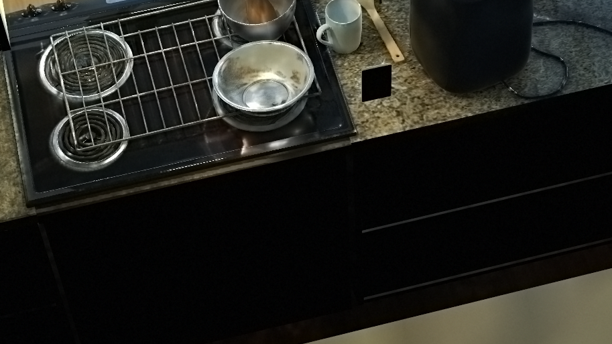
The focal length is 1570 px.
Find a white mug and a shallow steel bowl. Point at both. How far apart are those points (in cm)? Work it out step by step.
White mug: pixel (345, 13), depth ≈ 394.9 cm
Shallow steel bowl: pixel (267, 77), depth ≈ 385.7 cm
Offset across the image ≈ 25.3 cm
Depth offset = 394.9 - 385.7 = 9.2 cm
Total distance = √(offset across the image² + depth offset²) = √(25.3² + 9.2²) = 26.9 cm
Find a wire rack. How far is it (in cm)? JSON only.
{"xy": [62, 84], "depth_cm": 387.1}
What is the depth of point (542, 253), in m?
4.444
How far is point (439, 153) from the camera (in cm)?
392.7
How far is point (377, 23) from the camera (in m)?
4.004
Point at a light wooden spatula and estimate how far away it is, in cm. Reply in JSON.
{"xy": [389, 43], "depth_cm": 396.0}
